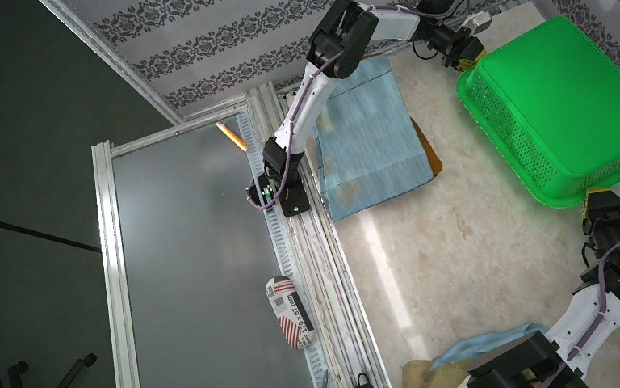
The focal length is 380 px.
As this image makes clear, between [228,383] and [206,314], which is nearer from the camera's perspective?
[228,383]

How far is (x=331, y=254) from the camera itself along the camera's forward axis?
3.005 feet

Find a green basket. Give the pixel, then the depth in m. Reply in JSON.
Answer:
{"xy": [571, 116], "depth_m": 0.722}

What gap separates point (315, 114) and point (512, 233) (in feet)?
1.670

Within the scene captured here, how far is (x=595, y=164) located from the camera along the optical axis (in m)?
0.687

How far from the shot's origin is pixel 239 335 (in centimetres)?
89.6

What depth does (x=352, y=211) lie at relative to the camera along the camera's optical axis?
0.869m

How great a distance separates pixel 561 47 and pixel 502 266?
46.2 cm

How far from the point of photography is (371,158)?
867 millimetres

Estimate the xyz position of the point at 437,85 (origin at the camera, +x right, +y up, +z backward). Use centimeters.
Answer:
(33.6, 28.5, -100.3)

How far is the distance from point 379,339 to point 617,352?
45.3 centimetres

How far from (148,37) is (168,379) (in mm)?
789

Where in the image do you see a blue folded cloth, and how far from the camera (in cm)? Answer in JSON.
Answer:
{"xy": [361, 151], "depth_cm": 87.9}

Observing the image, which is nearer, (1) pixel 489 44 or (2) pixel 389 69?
(2) pixel 389 69

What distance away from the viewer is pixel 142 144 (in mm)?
1134

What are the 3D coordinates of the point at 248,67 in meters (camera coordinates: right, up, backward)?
(-0.169, 0.346, -1.046)

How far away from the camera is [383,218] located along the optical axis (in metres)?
0.918

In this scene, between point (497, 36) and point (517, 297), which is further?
point (497, 36)

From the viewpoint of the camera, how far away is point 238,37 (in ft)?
3.100
